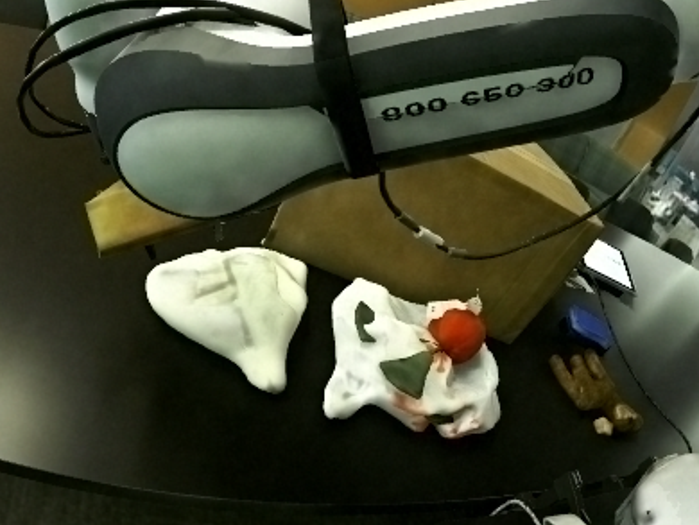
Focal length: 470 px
The point at 162,497 sits 37 cm from the camera.
The vector from the point at 692,13 to the crumpled cloth seen at 248,296 has a length of 47 cm.
The crumpled cloth seen at 248,296 is at a depth of 51 cm.
Taking the point at 215,99 as the reference, the point at 133,386 is farther away by 27 cm.
